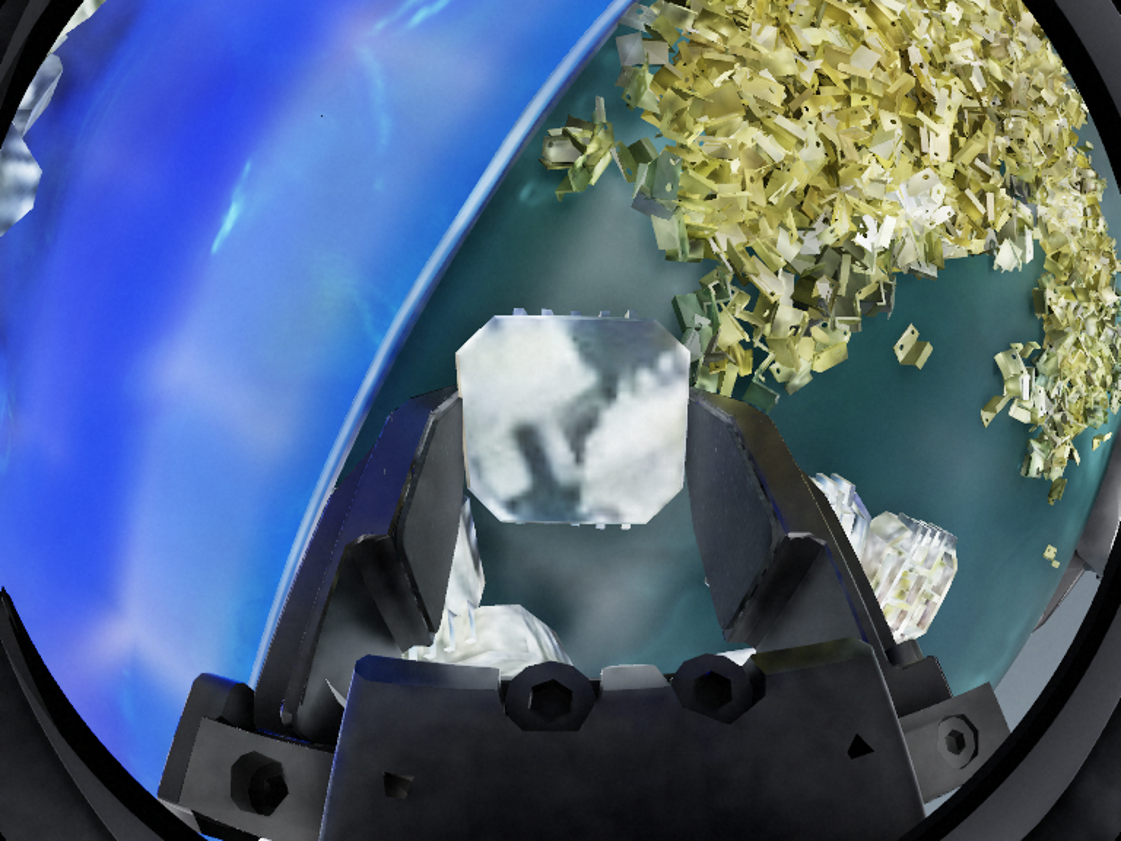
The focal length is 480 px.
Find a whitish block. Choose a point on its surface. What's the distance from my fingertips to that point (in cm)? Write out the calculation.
Where the fingertips would meet: pixel (575, 393), depth ≈ 10.5 cm
Whitish block: pixel (593, 416), depth ≈ 9.4 cm
Forward = object depth − fingertip depth = 9.4 − 10.5 = -1.1 cm
Right of the fingertips ≈ 0.3 cm
Down from the fingertips ≈ 0.5 cm
Straight-line distance = √(forward² + right² + down²) = √((-1.1)² + 0.3² + 0.5²) = 1.2 cm
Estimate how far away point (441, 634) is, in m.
0.108
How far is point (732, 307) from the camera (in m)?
0.117
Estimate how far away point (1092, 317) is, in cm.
12.2
